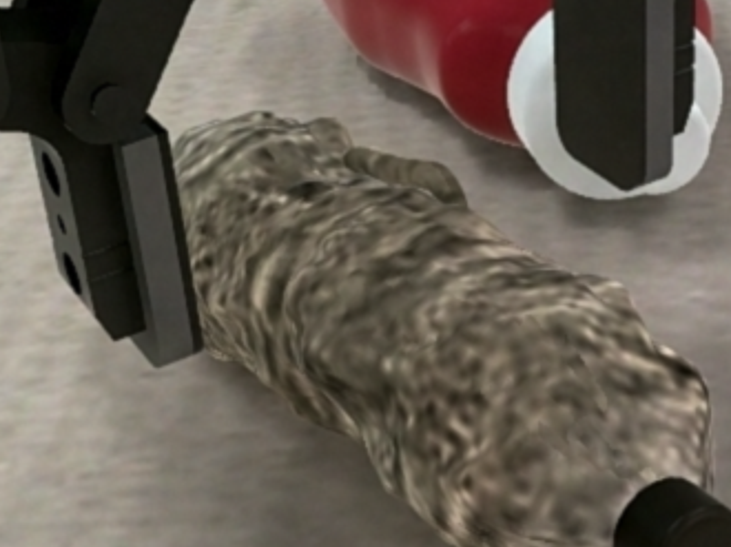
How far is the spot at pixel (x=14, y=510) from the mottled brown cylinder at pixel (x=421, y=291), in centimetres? 8.5 cm
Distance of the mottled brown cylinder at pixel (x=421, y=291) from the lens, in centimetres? 25.7 cm
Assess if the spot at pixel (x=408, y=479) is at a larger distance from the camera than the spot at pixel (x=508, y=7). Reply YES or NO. NO
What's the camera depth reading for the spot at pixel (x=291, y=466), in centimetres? 29.8 cm
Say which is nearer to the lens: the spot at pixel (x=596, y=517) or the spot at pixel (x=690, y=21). The spot at pixel (x=596, y=517)
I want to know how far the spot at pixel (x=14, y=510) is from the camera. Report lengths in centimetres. 29.7 cm
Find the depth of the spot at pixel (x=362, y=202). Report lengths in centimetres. 28.6 cm
